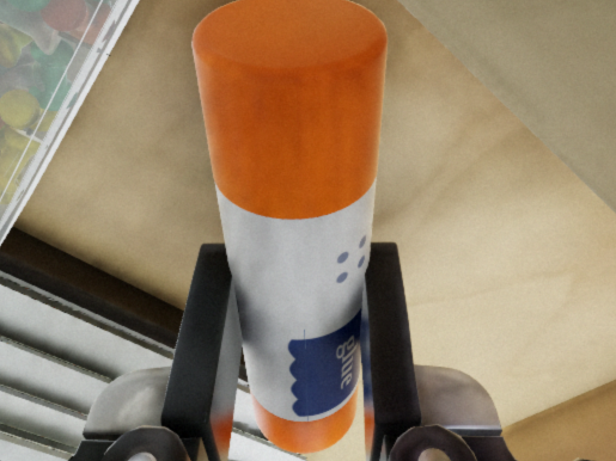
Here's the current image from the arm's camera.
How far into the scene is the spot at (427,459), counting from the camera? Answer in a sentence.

It's about 0.073 m away.

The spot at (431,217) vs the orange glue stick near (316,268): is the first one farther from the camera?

Yes

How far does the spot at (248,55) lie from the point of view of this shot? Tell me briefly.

Around 0.067 m.

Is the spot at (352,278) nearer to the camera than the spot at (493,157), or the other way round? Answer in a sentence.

The spot at (352,278) is closer.

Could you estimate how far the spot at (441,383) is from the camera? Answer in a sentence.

The camera is 0.086 m from the spot at (441,383).

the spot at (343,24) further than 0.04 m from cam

Yes

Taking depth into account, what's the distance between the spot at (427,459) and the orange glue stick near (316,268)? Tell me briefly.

Estimated: 0.032 m.

